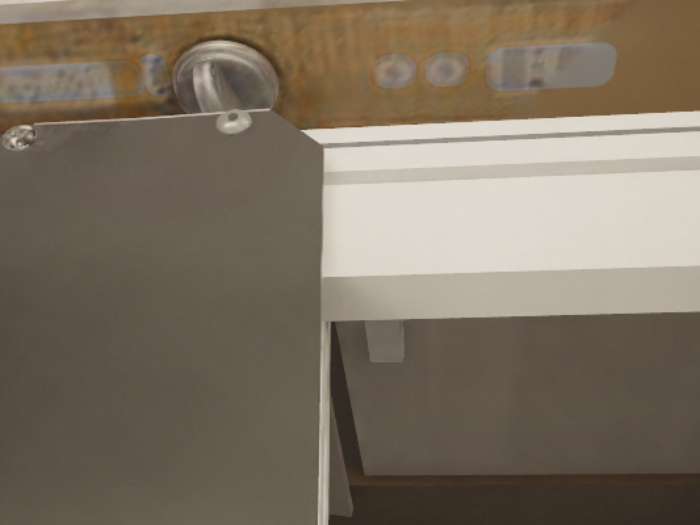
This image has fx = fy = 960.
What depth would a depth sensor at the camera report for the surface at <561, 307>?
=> 268 millimetres
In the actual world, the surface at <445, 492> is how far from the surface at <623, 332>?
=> 263 millimetres
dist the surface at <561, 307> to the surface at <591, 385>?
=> 472 millimetres
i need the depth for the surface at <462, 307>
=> 269 millimetres
